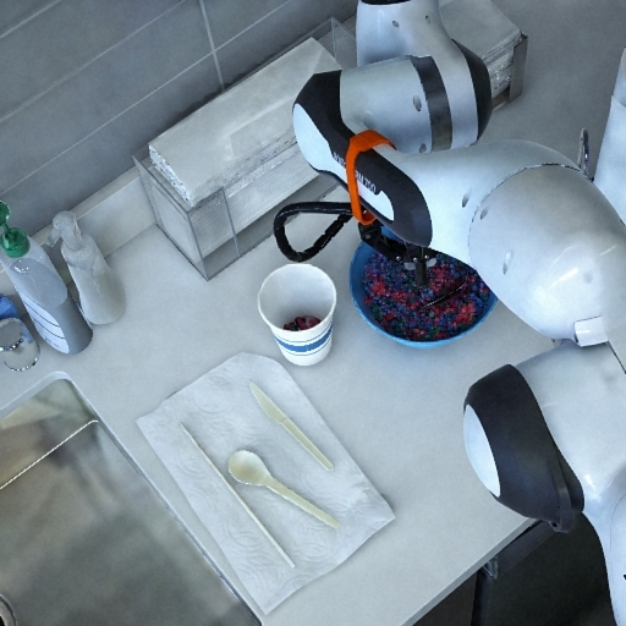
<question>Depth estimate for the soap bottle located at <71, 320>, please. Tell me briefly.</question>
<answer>Looks like 1.43 metres.</answer>
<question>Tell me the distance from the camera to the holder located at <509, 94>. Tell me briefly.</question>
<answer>I'd estimate 1.62 metres.</answer>
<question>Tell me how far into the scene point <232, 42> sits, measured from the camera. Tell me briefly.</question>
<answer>Its depth is about 1.46 metres.</answer>
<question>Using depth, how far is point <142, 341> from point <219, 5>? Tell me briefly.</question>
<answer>About 0.41 metres.</answer>
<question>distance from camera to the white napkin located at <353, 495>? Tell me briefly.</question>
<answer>I'd say 1.39 metres.</answer>
